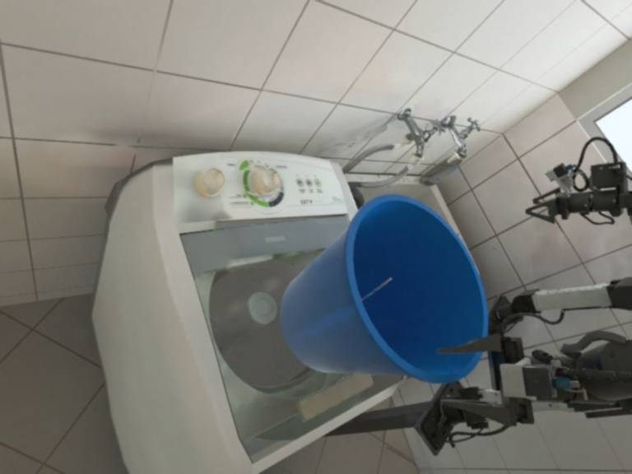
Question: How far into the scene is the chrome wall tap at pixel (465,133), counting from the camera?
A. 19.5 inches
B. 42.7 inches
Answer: B. 42.7 inches

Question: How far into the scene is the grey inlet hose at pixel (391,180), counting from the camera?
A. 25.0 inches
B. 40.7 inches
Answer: B. 40.7 inches

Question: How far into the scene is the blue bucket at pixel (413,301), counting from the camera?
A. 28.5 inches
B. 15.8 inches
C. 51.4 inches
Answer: A. 28.5 inches

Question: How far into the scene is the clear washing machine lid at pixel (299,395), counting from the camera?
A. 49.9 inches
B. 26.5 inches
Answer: B. 26.5 inches

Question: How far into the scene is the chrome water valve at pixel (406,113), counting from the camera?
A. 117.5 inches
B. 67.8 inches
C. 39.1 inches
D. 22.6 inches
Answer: C. 39.1 inches

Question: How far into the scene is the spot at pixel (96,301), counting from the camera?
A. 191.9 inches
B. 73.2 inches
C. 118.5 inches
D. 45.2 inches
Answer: D. 45.2 inches

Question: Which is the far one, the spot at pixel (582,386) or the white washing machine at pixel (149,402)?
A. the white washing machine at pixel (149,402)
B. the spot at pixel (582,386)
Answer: A. the white washing machine at pixel (149,402)

